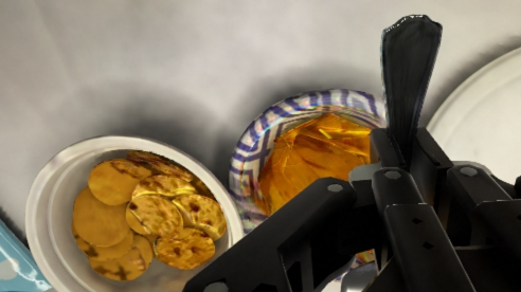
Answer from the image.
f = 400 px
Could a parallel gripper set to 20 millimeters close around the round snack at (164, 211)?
No
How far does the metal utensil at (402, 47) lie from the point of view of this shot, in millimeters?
135 millimeters
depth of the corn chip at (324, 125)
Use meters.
0.29 meters
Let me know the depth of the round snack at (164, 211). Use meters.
0.30 meters
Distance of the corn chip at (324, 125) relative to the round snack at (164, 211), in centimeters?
13 centimeters
